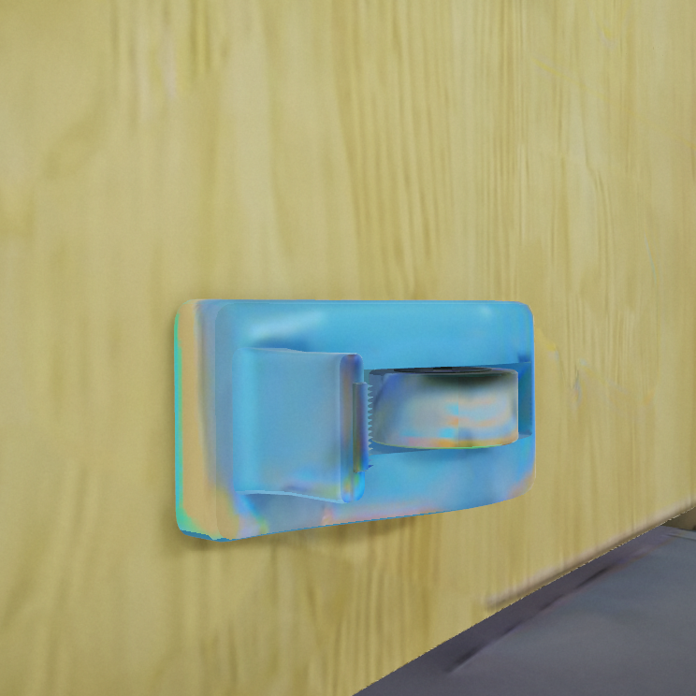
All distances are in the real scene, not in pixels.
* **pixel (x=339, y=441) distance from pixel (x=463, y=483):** 5.8 cm.
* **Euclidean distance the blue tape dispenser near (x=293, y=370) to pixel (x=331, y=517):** 4.3 cm.
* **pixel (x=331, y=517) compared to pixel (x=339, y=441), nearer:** Pixel (x=339, y=441).
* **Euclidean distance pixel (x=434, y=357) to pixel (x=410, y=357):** 0.7 cm.
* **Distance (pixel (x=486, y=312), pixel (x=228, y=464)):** 8.0 cm.
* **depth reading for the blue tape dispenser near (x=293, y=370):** 18.1 cm.
